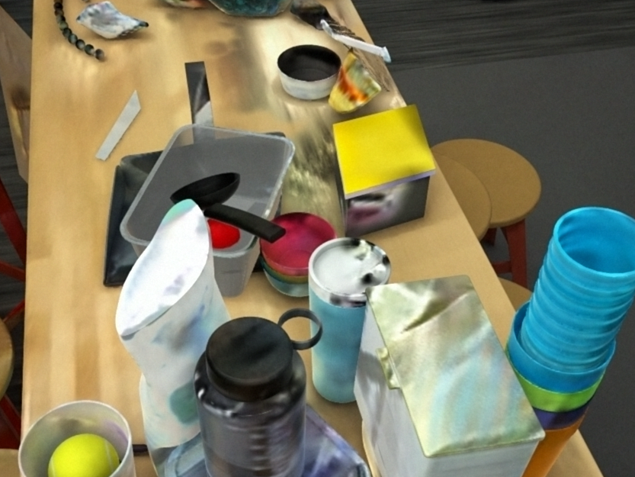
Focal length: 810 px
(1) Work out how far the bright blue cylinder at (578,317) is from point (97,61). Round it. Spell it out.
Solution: one hundred five centimetres
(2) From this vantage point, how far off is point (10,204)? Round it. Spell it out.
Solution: one hundred eighty-six centimetres
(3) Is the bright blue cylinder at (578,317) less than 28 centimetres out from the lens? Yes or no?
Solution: no
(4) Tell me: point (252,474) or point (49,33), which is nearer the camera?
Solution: point (252,474)
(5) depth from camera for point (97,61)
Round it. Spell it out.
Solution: one hundred forty-one centimetres
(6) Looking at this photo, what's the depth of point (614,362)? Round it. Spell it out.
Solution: two hundred twenty centimetres
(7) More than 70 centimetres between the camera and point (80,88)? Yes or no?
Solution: yes
